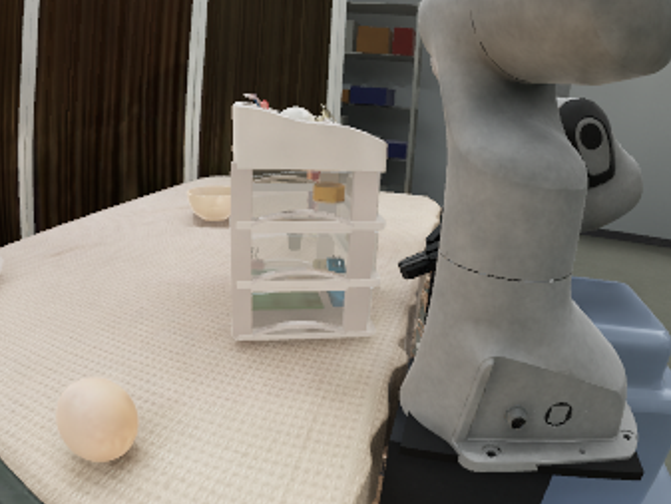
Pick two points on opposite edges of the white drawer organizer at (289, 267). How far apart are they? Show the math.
Real size ≈ 15.6 cm
Edges: (229, 221), (386, 221)
Apparent size = 386 - 229 = 157 px
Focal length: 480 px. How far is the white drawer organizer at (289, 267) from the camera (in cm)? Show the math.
Depth = focal length · real size / apparent size = 480 · 15.6 / 157 = 47.7 cm
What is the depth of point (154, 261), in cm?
70.8
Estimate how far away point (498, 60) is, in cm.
30.6
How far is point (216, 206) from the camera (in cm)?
91.0
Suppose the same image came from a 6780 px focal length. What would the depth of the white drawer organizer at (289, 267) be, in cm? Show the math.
Depth = focal length · real size / apparent size = 6780 · 15.6 / 157 = 673.7 cm
